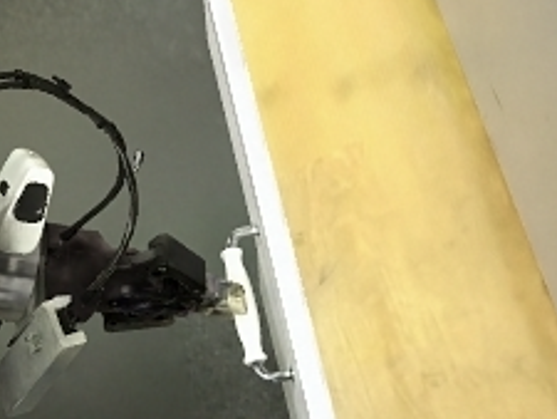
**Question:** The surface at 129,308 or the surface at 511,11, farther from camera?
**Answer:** Looks like the surface at 129,308.

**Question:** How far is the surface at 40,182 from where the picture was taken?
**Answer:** I'd estimate 106.1 centimetres.

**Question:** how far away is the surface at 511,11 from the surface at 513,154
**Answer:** Somewhere around 12.3 centimetres.

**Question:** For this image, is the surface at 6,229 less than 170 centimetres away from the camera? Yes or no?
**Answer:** yes

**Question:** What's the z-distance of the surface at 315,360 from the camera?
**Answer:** I'd say 110.3 centimetres.

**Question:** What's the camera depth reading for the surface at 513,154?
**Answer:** It's 104.4 centimetres away.

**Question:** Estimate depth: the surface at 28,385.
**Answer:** Roughly 106.0 centimetres.

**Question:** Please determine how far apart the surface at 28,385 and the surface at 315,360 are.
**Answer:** The distance is about 21.8 centimetres.

